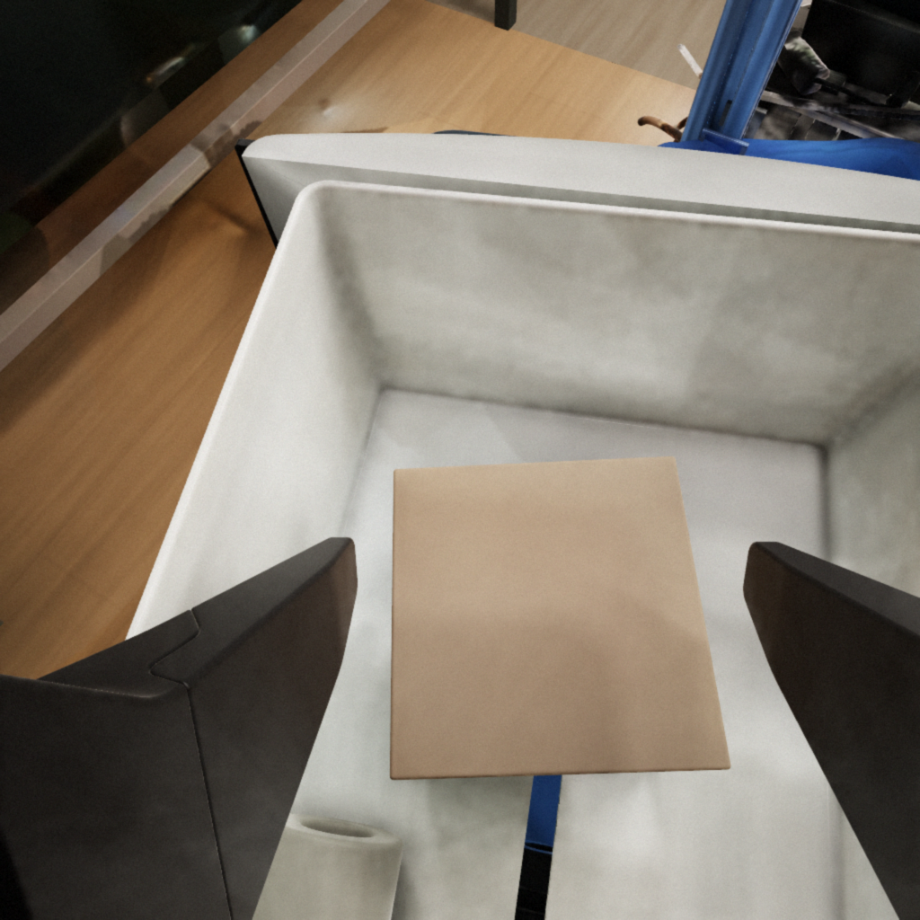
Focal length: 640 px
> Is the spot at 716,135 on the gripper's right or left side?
right
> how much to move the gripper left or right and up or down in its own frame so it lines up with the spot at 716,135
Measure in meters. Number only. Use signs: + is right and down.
[0.107, -0.102]
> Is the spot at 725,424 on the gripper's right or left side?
right
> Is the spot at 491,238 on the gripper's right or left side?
left
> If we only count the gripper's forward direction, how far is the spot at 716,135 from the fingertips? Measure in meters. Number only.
0.288
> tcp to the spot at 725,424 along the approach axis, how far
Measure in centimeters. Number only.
8.8
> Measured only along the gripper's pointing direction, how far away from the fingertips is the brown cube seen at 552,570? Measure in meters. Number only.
0.012
